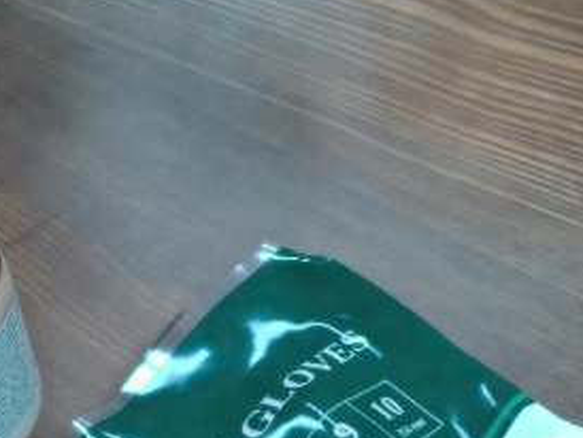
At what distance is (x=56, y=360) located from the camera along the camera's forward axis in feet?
1.230

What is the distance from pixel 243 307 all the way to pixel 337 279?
0.032 meters

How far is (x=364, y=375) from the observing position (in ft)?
1.043

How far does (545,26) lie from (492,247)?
0.178 meters

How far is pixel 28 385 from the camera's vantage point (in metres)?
0.337

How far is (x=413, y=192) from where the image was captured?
1.414ft

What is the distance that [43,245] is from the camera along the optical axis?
1.391 feet

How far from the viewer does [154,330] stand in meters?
0.382

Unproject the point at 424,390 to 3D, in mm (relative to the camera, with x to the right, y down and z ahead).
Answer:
(41, 52, 318)

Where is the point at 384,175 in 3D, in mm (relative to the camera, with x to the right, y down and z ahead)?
(40, -19, 442)

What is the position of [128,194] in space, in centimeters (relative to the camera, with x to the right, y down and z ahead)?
(-7.0, -1.1, 44.6)

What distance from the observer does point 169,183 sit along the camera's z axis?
0.449 m

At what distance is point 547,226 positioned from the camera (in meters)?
0.408

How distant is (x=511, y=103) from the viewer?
476 mm
